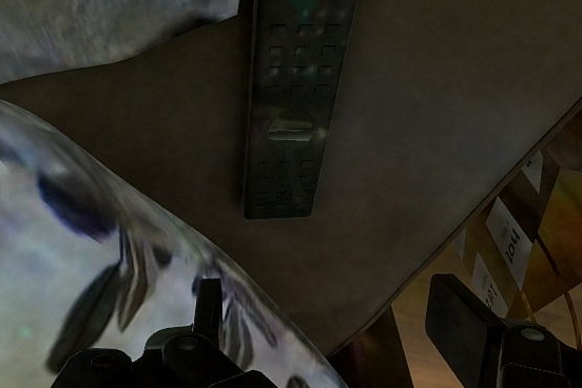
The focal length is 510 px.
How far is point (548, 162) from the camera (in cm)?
47.8
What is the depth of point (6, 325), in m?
0.138
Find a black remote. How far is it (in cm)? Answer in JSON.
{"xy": [282, 42], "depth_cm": 27.2}
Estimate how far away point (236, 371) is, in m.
0.106
